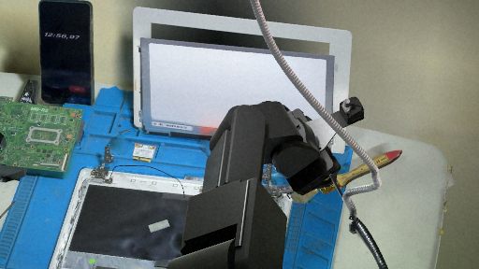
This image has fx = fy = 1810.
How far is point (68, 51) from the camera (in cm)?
261.0
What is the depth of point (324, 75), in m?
2.490
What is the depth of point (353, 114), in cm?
237.4
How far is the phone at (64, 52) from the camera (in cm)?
268.1
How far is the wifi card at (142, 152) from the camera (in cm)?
267.2
